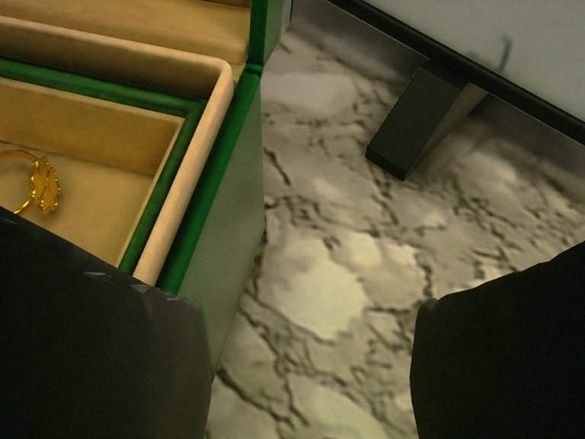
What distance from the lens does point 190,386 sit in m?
0.069

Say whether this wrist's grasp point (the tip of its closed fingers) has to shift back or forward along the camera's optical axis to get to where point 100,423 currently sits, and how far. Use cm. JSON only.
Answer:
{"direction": "back", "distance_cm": 3.5}

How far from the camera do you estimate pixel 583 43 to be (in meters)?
0.169

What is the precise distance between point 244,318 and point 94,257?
12.4 cm

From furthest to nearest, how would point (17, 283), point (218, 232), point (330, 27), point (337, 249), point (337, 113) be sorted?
point (330, 27) → point (337, 113) → point (337, 249) → point (218, 232) → point (17, 283)

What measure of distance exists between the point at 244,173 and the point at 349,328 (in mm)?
53

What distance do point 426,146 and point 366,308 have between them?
51 millimetres

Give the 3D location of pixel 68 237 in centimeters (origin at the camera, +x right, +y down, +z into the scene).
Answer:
(-4.6, 0.4, 13.6)

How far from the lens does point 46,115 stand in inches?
5.42

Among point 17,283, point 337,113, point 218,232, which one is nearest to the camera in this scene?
point 17,283

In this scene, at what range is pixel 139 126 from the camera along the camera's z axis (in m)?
0.133

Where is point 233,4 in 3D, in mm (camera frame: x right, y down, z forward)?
(-13, -47, 146)

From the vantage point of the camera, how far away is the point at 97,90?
13.0 centimetres

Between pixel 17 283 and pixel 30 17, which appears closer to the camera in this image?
pixel 17 283

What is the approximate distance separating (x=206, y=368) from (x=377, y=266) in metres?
0.104

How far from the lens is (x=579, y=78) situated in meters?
0.172

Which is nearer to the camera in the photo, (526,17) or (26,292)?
(26,292)

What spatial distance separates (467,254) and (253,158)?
70 mm

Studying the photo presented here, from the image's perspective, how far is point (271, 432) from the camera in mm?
152

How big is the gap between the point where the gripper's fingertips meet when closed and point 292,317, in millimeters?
93

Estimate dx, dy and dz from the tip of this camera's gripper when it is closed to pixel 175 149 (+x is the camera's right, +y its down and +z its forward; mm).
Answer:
(-24, -21, 46)

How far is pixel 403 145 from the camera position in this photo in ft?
0.616

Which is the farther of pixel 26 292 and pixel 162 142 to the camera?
pixel 162 142

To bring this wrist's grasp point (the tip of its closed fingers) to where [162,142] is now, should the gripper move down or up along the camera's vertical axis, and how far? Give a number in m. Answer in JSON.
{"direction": "up", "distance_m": 0.023}

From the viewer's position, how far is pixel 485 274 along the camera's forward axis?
17.6 centimetres

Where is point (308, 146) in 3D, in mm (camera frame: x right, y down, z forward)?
(5, -22, 199)

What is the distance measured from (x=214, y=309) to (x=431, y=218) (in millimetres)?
74
